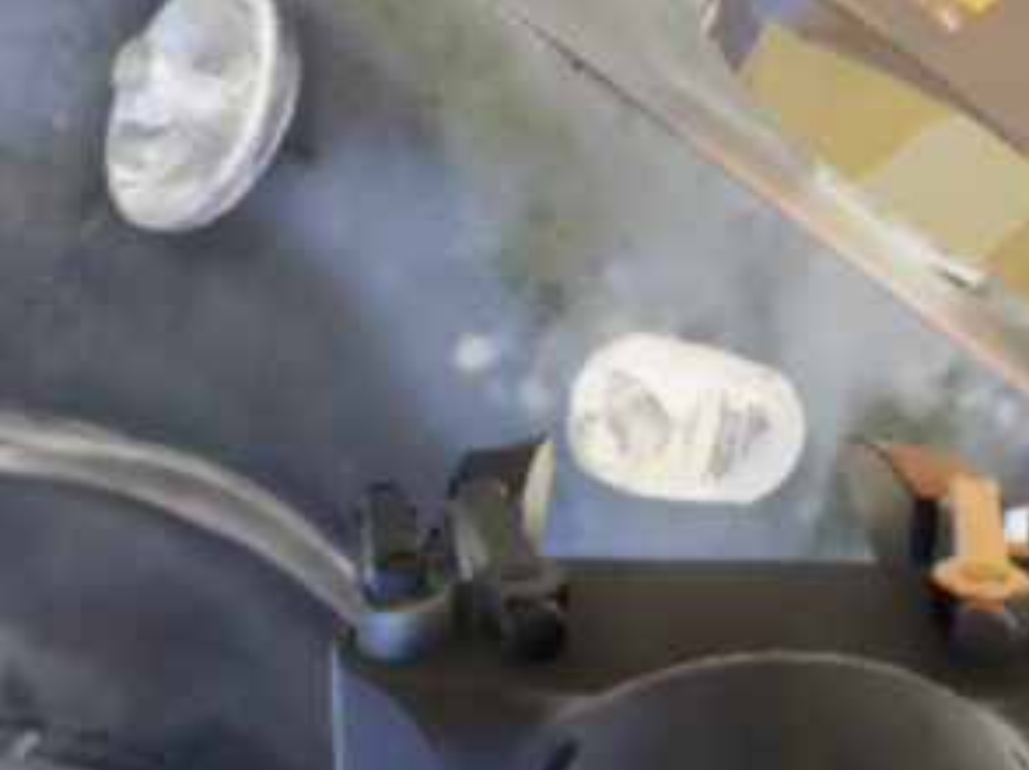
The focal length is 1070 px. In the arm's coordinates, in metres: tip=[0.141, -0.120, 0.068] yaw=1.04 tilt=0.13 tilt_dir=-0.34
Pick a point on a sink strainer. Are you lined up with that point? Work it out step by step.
Sink strainer: pixel (176, 145)
Going straight down, the gripper lands at: (694, 441)
Gap right in the image ≈ -0.113 m
Gap up in the image ≈ 0.064 m
Image right, in the arm's axes = (cos(yaw), sin(yaw)) = (cos(1.04), sin(1.04)) = (0.506, 0.862)
Image up, in the arm's axes = (-sin(yaw), cos(yaw)) = (-0.862, 0.506)
Move = gap right × image right + gap up × image up = -0.113 × (0.506, 0.862) + 0.064 × (-0.862, 0.506) = (-0.112, -0.065) m
Target = tip + move = (0.141, -0.120) + (-0.112, -0.065) = (0.029, -0.185) m
Distance to move = √((-0.112)² + (-0.065)²) = 0.129 m
Lined up (within 0.02 m)? 0.129 ≥ 0.02, so no
